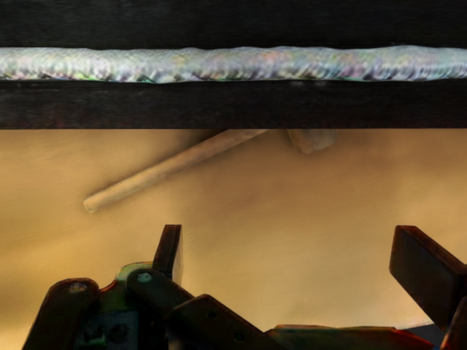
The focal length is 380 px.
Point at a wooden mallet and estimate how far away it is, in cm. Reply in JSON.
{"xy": [135, 183], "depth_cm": 26.1}
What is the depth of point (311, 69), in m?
0.185
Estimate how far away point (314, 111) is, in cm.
20.0
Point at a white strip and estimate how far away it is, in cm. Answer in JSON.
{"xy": [216, 68], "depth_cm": 18.8}
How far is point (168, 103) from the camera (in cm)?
20.2
